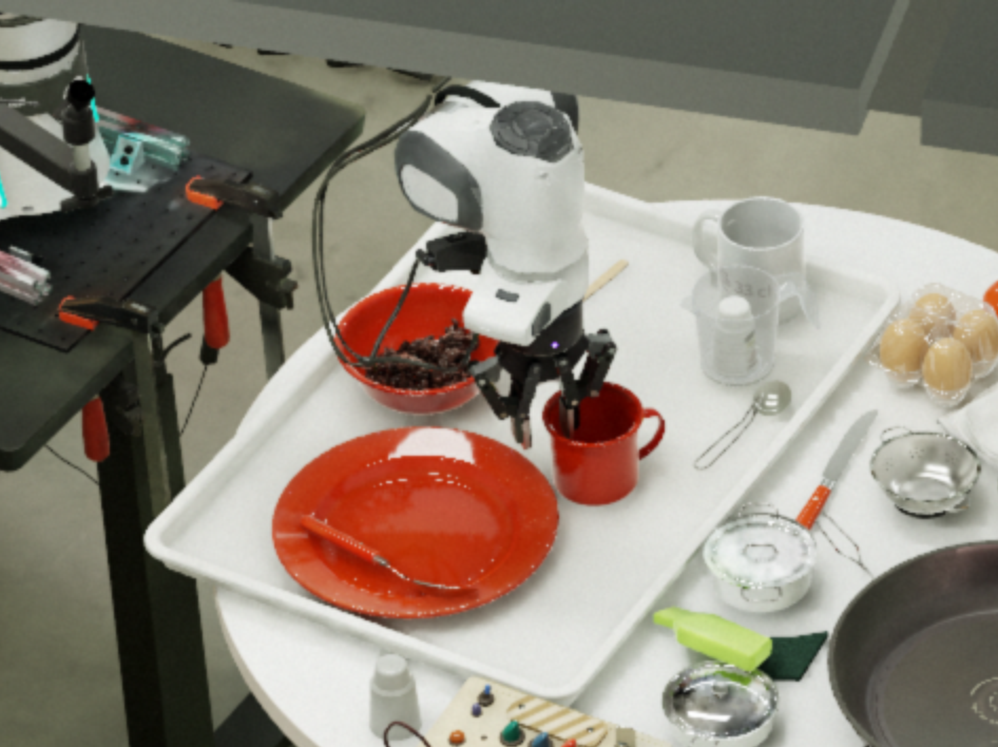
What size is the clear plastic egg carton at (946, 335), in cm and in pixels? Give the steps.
Actual size: about 10.9 cm
Opposite edges: (900, 388), (980, 299)
Size in the image = sqrt((980 - 900)^2 + (388 - 299)^2) = 120 px
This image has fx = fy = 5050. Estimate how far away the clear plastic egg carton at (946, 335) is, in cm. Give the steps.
Depth = focal length * actual size / size in the image = 5050 * 10.9 / 120 = 458.7 cm
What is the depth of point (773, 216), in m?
4.743
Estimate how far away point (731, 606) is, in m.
4.459
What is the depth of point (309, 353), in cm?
476.6
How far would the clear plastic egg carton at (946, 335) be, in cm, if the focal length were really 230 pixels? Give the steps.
Depth = focal length * actual size / size in the image = 230 * 10.9 / 120 = 20.9 cm
